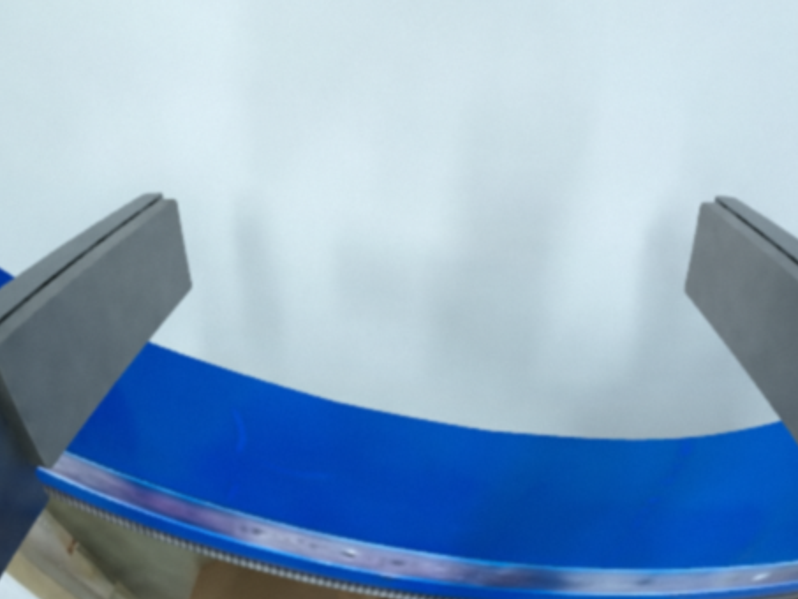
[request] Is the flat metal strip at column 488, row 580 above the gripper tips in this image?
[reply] No.
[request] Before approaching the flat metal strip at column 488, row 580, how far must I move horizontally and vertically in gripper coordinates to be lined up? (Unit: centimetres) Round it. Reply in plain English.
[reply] Move 4 cm to the right and 32 cm down.
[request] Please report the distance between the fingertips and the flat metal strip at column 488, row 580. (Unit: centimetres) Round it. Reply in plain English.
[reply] I'd put it at 35 cm.
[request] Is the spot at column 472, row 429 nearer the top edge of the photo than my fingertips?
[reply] No.
